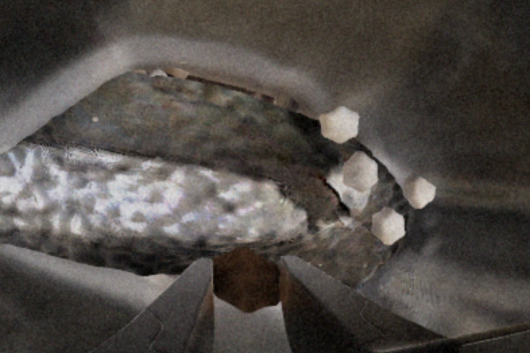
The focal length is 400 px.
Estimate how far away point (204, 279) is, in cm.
9.0
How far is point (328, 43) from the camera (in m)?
0.087
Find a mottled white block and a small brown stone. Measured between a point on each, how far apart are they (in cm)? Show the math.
Mottled white block: pixel (165, 206), depth ≈ 12.7 cm
Small brown stone: pixel (250, 274), depth ≈ 10.4 cm
Gap in the image plane ≈ 3.2 cm
Depth gap = 12.7 - 10.4 = 2.3 cm
Distance = √(gap in the image plane² + depth gap²) = √(3.2² + 2.3²) = 3.9 cm
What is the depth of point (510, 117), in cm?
7.0
